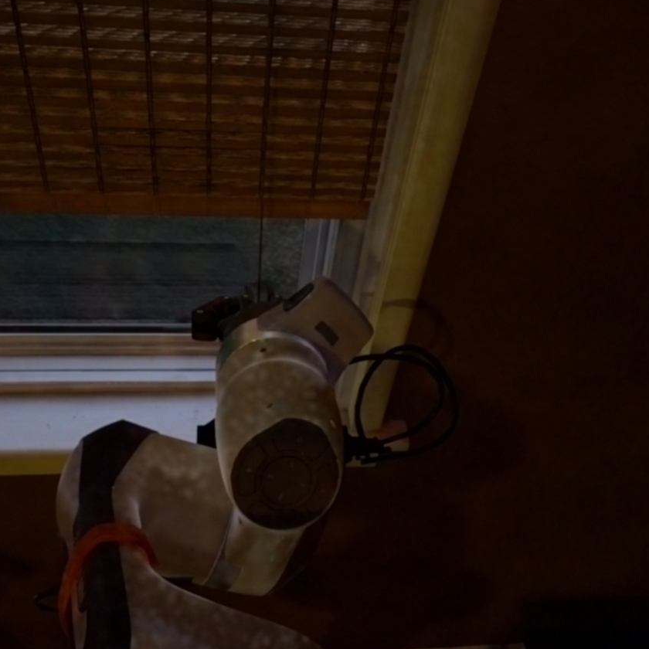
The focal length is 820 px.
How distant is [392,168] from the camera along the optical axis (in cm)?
79.2

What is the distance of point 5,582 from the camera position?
4.460ft

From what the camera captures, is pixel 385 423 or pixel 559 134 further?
pixel 385 423

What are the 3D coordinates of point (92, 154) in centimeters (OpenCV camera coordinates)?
(-21.4, -15.6, 75.6)

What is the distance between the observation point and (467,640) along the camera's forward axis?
179.2 centimetres

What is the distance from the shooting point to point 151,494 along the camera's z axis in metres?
0.545

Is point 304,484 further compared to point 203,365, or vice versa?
point 203,365

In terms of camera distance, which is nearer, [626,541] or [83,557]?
[83,557]

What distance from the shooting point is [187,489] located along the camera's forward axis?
1.822 ft

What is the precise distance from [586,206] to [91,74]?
49.0 cm

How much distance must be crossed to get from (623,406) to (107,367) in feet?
2.292

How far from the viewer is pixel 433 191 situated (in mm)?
771

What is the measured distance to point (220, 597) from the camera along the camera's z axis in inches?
58.59

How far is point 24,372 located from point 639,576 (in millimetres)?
1221

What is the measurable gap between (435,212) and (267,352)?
27.9 cm

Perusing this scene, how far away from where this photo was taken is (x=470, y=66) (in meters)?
0.673

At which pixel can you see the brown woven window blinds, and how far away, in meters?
(35,145), 0.744 meters

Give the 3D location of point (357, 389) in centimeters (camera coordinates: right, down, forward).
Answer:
(4.1, 8.2, 103.1)
